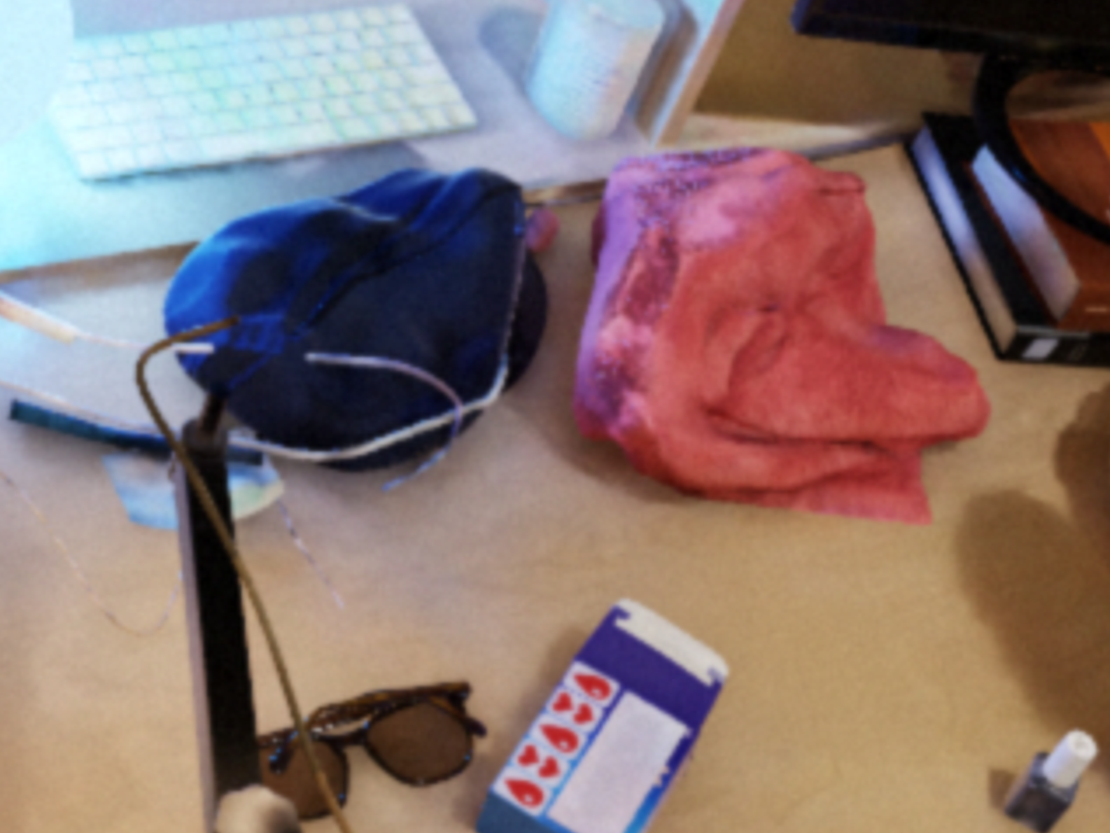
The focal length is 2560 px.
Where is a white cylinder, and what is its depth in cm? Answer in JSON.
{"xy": [569, 57], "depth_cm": 163.2}
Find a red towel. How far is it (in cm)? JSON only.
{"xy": [723, 264], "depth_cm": 144.2}
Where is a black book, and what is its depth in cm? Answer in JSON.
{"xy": [954, 190], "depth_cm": 170.1}
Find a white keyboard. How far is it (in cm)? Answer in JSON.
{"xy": [218, 85], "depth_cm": 159.8}
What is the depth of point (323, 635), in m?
1.336
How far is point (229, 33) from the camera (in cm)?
163.4
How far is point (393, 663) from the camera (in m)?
1.334
